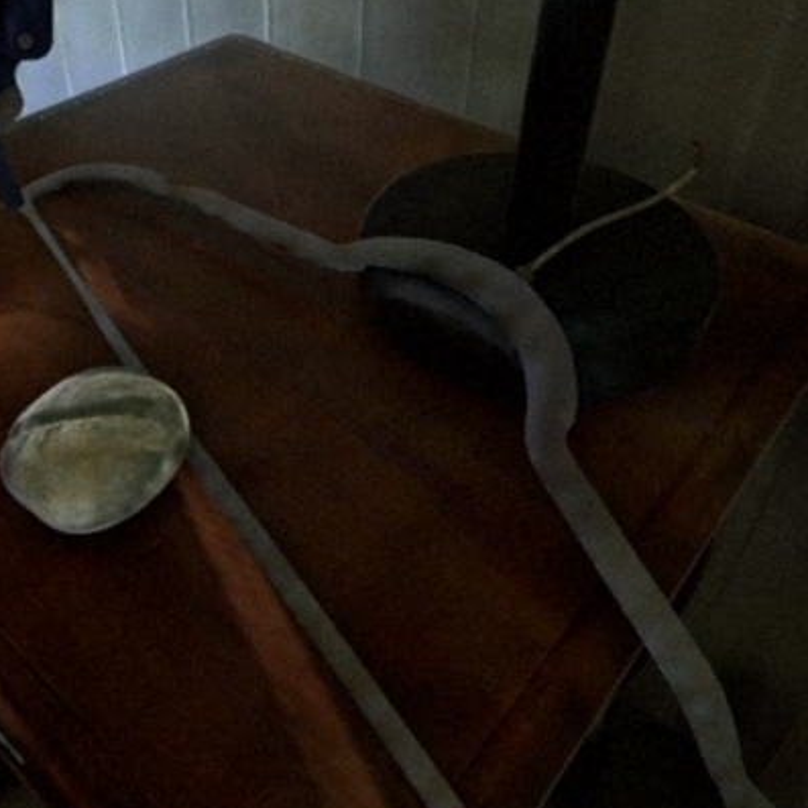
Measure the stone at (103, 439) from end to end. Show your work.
Actual size ≈ 5.7 cm
Edge pixels: (32, 511), (161, 382)
Size in the image = √((161 - 32)² + (511 - 382)²) = 182 px
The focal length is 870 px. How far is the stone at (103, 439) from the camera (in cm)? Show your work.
Depth = focal length · actual size / size in the image = 870 · 5.7 / 182 = 27.2 cm
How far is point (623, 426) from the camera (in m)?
0.314
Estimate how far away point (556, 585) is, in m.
0.264
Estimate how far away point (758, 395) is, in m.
0.329
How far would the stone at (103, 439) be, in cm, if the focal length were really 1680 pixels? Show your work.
Depth = focal length · actual size / size in the image = 1680 · 5.7 / 182 = 52.6 cm
